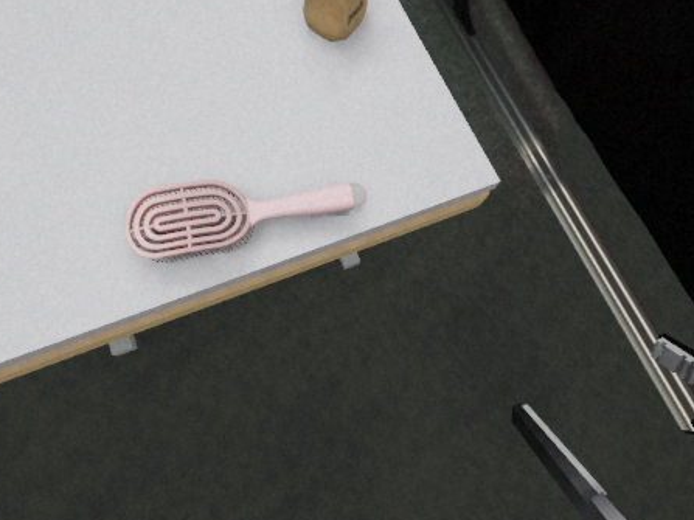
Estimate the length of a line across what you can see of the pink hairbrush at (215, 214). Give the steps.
Physical size: about 23.6 cm
Opposite edges: (124, 230), (364, 190)
Apparent size = sqrt((364 - 124)^2 + (230 - 190)^2) = 243 px
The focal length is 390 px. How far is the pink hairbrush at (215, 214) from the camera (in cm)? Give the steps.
Depth = focal length * physical size / apparent size = 390 * 23.6 / 243 = 37.9 cm
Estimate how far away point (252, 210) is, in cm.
39.2
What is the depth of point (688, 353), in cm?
18.4
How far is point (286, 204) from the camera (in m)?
0.394
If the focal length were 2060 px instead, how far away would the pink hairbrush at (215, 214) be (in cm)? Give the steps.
Depth = focal length * physical size / apparent size = 2060 * 23.6 / 243 = 200.1 cm
